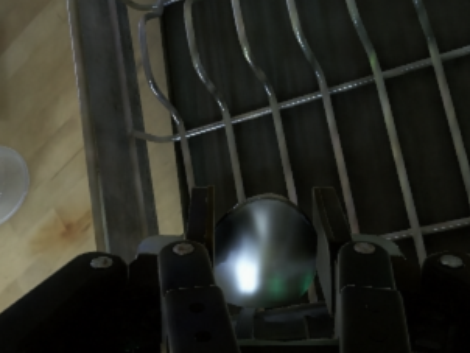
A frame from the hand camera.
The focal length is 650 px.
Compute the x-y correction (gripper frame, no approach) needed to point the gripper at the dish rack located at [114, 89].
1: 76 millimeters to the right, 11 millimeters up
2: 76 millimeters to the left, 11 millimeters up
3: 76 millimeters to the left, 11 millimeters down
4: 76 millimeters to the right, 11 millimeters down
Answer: 3
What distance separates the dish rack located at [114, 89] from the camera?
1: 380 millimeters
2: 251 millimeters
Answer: 1
